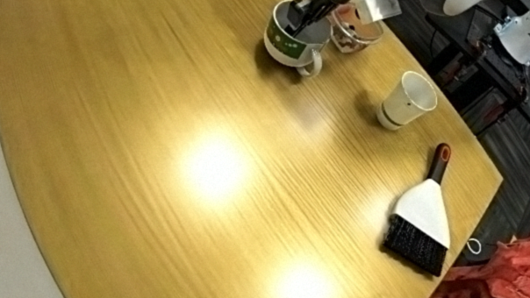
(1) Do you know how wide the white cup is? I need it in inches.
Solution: 3 in
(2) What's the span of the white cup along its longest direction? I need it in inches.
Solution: 5 in
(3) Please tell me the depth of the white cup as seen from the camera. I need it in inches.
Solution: 26 in
